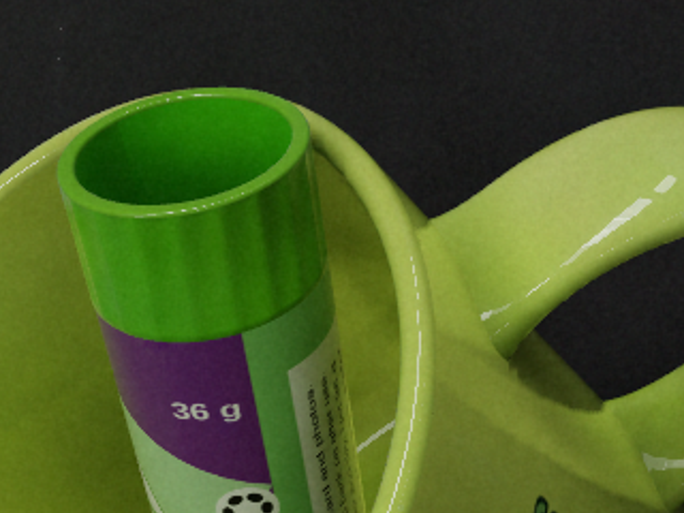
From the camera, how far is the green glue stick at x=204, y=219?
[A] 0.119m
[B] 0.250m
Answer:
A
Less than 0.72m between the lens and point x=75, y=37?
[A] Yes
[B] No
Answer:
A
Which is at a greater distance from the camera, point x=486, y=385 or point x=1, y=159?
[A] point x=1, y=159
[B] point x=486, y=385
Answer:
A
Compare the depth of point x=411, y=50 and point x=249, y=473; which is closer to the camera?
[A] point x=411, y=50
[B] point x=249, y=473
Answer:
B
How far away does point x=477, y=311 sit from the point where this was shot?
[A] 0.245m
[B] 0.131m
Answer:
B
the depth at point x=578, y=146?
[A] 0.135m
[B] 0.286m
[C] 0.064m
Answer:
A
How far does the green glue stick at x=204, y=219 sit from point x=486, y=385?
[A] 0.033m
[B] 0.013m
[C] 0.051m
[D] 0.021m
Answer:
A
